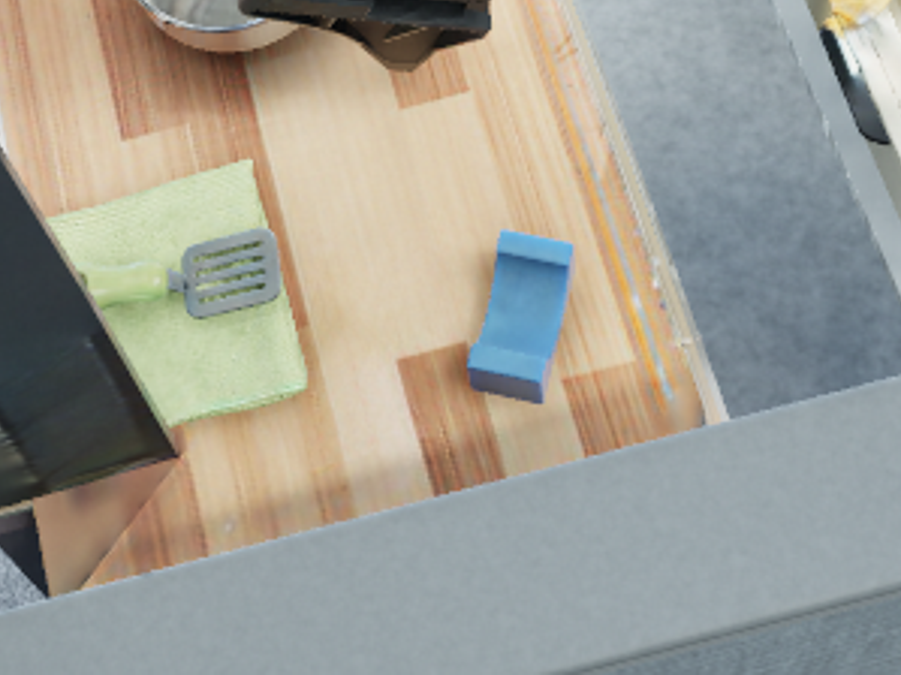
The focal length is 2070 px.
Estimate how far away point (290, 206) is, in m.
0.882
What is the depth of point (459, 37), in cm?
82.2
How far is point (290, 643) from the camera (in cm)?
56.2
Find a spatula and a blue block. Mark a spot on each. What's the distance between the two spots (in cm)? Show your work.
Spatula: at (131, 278), depth ~ 85.3 cm
Blue block: at (495, 366), depth ~ 80.6 cm
Offset across the image ~ 14.8 cm
Depth offset = 85.3 - 80.6 = 4.7 cm
Total distance = sqrt(offset across the image**2 + depth offset**2) = sqrt(14.8**2 + 4.7**2) = 15.5 cm
